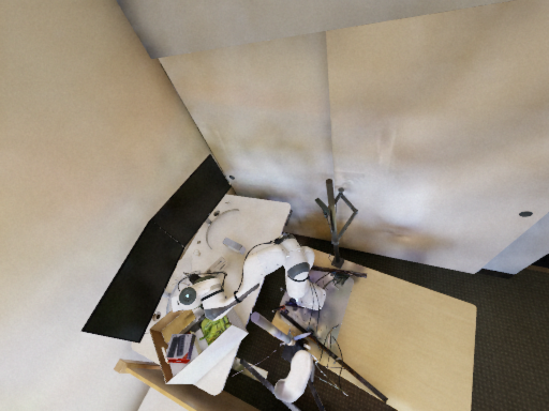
Query: Depth estimate for the large open box @ column 193, row 375, please. A rough figure will do. Tell me briefly.
Result: Somewhere near 1.2 m.
Query: I'd like to know how much farther the surface at column 357, row 406 is than the flat white box @ column 174, row 366 from where the camera is. A rough figure will do. Answer in a sentence.
Result: The surface at column 357, row 406 is farther by 0.6 m.
Query: What's the distance from my viewpoint to the monitor @ column 149, row 273? A rough figure will do. Tell me briefly.
Result: Approximately 1.4 m.
